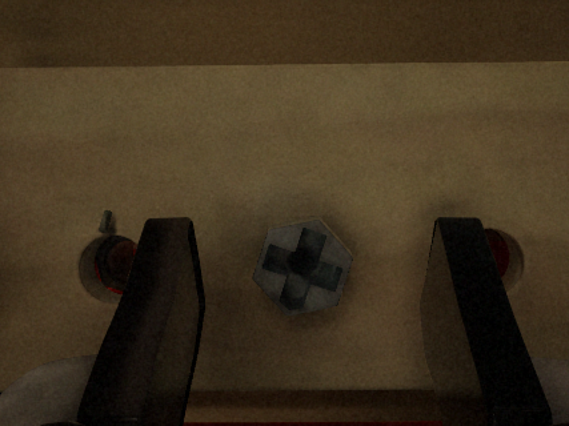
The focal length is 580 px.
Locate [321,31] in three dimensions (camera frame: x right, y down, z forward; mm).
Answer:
(15, -75, 237)

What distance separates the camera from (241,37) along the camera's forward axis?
0.783ft

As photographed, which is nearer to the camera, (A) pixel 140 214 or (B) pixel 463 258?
(B) pixel 463 258

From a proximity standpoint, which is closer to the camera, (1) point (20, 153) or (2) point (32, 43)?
(1) point (20, 153)

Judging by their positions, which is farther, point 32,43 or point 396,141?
point 32,43

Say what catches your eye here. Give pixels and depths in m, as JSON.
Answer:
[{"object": "gray hexagonal block", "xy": [308, 256], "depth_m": 0.120}]

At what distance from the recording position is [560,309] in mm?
121

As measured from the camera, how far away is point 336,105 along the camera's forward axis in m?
0.12

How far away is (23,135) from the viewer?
0.405 ft

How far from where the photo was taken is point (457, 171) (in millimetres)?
121

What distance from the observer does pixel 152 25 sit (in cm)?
24.0

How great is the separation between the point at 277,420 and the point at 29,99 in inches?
6.88

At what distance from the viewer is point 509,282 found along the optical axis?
12.5 centimetres

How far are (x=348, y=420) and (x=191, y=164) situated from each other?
16.4 cm

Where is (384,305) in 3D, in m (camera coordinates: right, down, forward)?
(0.021, 0.020, 0.123)

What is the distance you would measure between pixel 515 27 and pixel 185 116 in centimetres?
17.0

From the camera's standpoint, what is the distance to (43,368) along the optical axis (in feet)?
0.24

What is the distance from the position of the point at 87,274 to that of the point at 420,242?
0.07 metres
